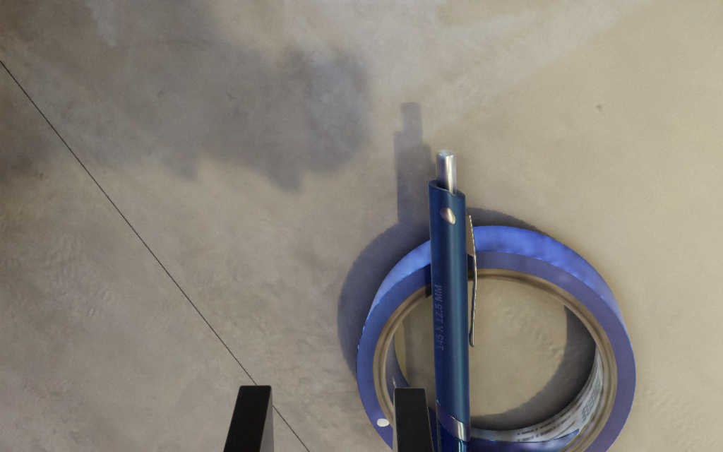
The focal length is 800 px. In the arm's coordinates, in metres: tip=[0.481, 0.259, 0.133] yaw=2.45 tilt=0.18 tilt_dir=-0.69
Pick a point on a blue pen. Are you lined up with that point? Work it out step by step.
Blue pen: pixel (453, 248)
Where the gripper would land: (400, 241)
Error right in the image ≈ 0.022 m
Error up in the image ≈ 0.013 m
Image right, in the arm's axes = (cos(yaw), sin(yaw)) = (cos(2.45), sin(2.45)) = (-0.770, 0.638)
Image up, in the arm's axes = (-sin(yaw), cos(yaw)) = (-0.638, -0.770)
Move = error right × image right + error up × image up = 0.022 × (-0.770, 0.638) + 0.013 × (-0.638, -0.770) = (-0.025, 0.004) m
New position = tip + move = (0.481, 0.259) + (-0.025, 0.004) = (0.456, 0.263) m
Distance to move = √((-0.025)² + 0.004²) = 0.025 m
Lined up (within 0.02 m)? 0.025 ≥ 0.02, so no
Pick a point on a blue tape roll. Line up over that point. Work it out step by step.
Blue tape roll: pixel (576, 431)
Where the gripper would land: (400, 241)
Error right in the image ≈ 0.066 m
Error up in the image ≈ -0.059 m
Image right, in the arm's axes = (cos(yaw), sin(yaw)) = (cos(2.45), sin(2.45)) = (-0.770, 0.638)
Image up, in the arm's axes = (-sin(yaw), cos(yaw)) = (-0.638, -0.770)
Move = error right × image right + error up × image up = 0.066 × (-0.770, 0.638) + (-0.059) × (-0.638, -0.770) = (-0.013, 0.088) m
New position = tip + move = (0.481, 0.259) + (-0.013, 0.088) = (0.468, 0.347) m
Distance to move = √((-0.013)² + 0.088²) = 0.089 m
Lined up already (within 0.02 m)? 0.089 ≥ 0.02, so no
